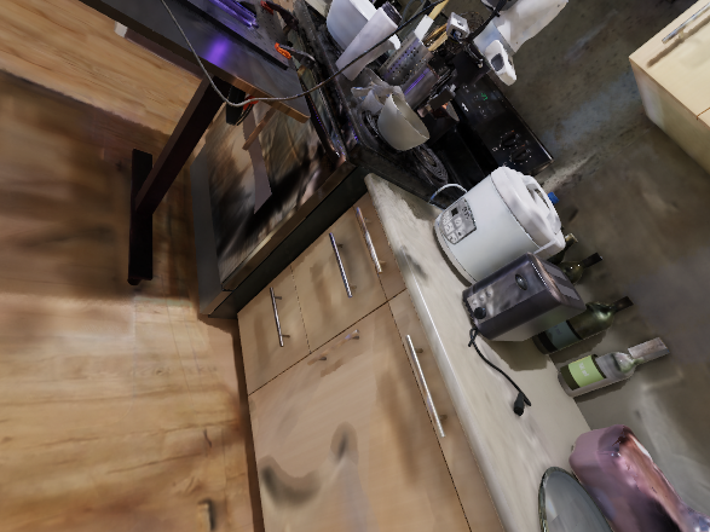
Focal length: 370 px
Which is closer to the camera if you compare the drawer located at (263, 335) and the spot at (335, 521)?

The spot at (335, 521)

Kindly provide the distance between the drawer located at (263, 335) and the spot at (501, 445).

80.6 cm

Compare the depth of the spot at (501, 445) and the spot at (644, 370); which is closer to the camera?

The spot at (501, 445)

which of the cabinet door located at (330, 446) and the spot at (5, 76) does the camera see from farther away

The spot at (5, 76)

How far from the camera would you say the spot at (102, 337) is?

111.2 cm

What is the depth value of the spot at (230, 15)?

80.4 cm

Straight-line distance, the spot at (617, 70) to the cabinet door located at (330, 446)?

139.3 cm

